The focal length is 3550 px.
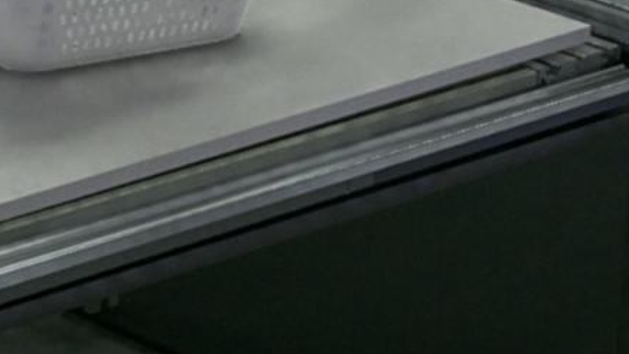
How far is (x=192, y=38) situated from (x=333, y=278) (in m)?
1.60

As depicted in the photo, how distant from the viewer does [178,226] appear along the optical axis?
2255mm

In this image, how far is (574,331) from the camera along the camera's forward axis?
3958mm

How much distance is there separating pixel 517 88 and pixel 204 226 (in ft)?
1.16

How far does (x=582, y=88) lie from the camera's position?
100.01 inches

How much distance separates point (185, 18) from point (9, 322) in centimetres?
36.7

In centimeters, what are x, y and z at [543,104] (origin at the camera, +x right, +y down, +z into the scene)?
(16.1, -5.1, 250.4)

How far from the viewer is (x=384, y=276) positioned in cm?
408.4

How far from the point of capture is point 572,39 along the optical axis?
256.7 cm

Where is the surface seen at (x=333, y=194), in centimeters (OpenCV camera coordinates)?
(1.3, 1.1, 234.3)

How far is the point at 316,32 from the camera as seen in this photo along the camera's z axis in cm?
253.8

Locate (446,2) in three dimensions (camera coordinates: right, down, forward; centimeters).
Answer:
(9.7, -12.9, 261.6)

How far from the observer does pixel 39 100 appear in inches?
93.66

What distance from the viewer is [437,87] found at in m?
2.47

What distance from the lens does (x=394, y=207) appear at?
429.4 cm
